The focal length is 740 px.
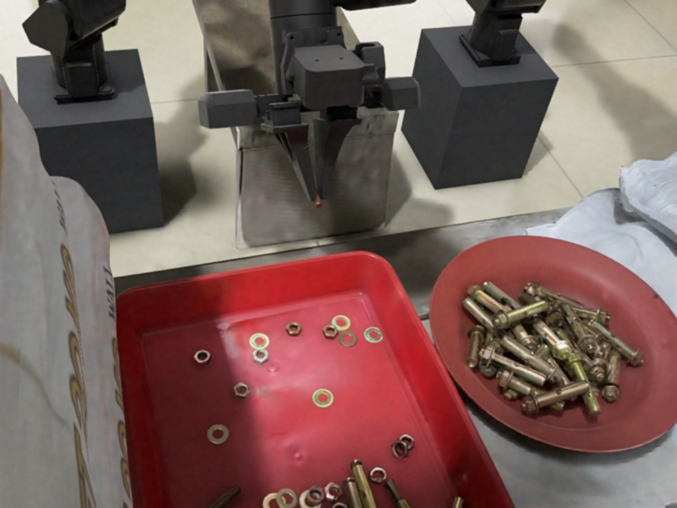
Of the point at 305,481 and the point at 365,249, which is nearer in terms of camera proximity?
the point at 305,481

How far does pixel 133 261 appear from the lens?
2.966 ft

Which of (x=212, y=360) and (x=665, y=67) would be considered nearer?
(x=212, y=360)

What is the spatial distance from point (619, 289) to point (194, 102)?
71.8cm

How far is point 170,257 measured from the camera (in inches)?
36.02

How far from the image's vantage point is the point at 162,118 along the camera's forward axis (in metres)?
1.101

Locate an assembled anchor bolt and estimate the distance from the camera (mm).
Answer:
[543, 368], 588 mm

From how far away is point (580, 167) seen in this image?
112.6 cm

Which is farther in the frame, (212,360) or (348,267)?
(348,267)

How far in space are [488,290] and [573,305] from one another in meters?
0.081

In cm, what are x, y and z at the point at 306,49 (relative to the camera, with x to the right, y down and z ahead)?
(-2.6, -16.3, 59.0)

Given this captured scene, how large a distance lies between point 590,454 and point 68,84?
2.099ft

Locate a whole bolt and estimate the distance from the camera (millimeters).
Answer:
[586, 342], 602 millimeters

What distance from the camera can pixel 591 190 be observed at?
3.574 feet

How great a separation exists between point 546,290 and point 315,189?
0.753 feet

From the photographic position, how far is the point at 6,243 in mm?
323

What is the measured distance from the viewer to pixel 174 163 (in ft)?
3.393

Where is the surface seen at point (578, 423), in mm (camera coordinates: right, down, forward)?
(193, 136, 592)

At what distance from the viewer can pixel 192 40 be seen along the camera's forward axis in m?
1.252
